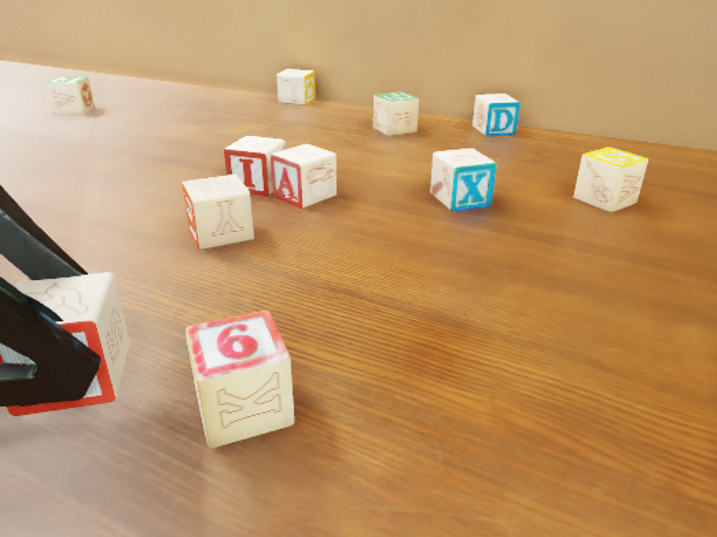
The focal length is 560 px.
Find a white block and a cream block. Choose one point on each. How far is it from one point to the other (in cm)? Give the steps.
White block: pixel (301, 84), depth ~ 56.5 cm
Cream block: pixel (246, 387), depth ~ 17.6 cm
Gap across the image ~ 22.2 cm
Depth gap = 56.5 - 17.6 = 38.9 cm
Distance = sqrt(gap across the image**2 + depth gap**2) = sqrt(22.2**2 + 38.9**2) = 44.8 cm
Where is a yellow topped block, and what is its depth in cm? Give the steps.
Pixel: (618, 181)
Edge pixels: (579, 171), (640, 188)
Apparent size = sqrt((640 - 579)**2 + (188 - 171)**2) = 63 px
Actual size ~ 4.0 cm
Distance from the camera = focal length * actual size / apparent size = 560 * 4.0 / 63 = 35.6 cm
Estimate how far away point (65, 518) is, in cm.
15.9
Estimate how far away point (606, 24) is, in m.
0.465
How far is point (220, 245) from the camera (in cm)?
30.2
